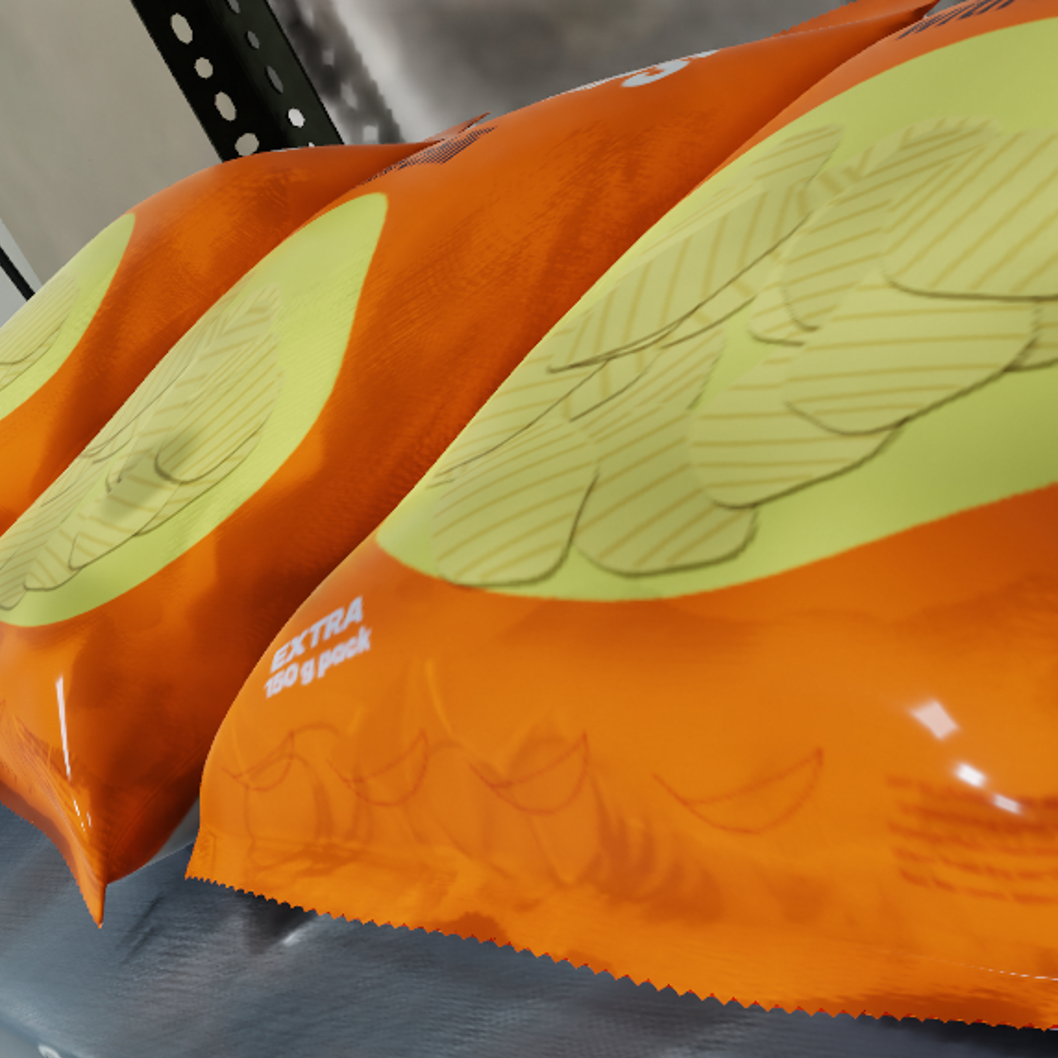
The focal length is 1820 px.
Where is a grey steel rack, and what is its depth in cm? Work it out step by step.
Location: (221, 50)
Edge pixels: (186, 100), (288, 42)
Size in the image = √((288 - 186)² + (100 - 42)²) = 117 px
Physical size ≈ 5.3 cm
Depth = focal length × physical size / size in the image = 1820 × 5.3 / 117 = 82.4 cm
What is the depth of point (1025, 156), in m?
0.268
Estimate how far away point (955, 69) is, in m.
0.312
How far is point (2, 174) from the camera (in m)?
1.117
